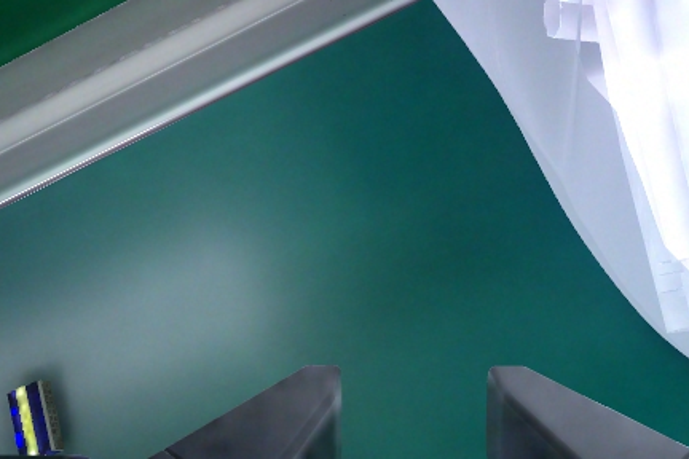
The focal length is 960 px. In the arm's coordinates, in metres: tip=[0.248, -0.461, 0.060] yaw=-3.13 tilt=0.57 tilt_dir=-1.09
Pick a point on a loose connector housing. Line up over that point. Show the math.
Loose connector housing: at (32, 424)
Where the gripper would land: (551, 442)
Offset right in the image ≈ -0.150 m
Offset up in the image ≈ 0.007 m
Image right, in the arm's axes = (cos(yaw), sin(yaw)) = (cos(-3.13), sin(-3.13)) = (-1.000, -0.012)
Image up, in the arm's axes = (-sin(yaw), cos(yaw)) = (0.012, -1.000)
Move = offset right × image right + offset up × image up = -0.150 × (-1.000, -0.012) + 0.007 × (0.012, -1.000) = (0.150, -0.005) m
Target = tip + move = (0.248, -0.461) + (0.150, -0.005) = (0.398, -0.466) m
Distance to move = √(0.150² + (-0.005)²) = 0.150 m
Lined up to begin with (within 0.02 m)? 0.150 ≥ 0.02, so no
